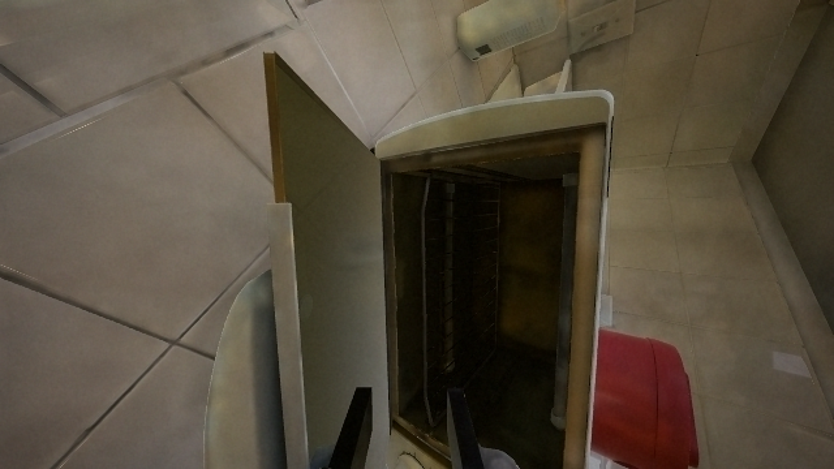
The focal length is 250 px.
Query: to point at the point at (163, 41) how must the gripper move in left right and up down
Result: 5.4 in left; 7.3 in up
Query: Camera distance of the point at (541, 269)?
Result: Approximately 13.5 in
Query: How much farther forward along the gripper's axis is the point at (163, 41) than the fingertips?
Result: Approximately 1.5 in
Query: Looking at the wrist camera feed, what's the up/down separation between the point at (610, 430) and the gripper's pointing line?
Result: 3.8 in down
Query: How far forward must the end effector still travel before its fingertips come level with the point at (610, 430)?
Result: Approximately 3.4 in
Query: For alignment with the point at (541, 269), how should the TCP move sideways and vertically in the tool frame?
Result: 7.0 in right; 0.4 in up
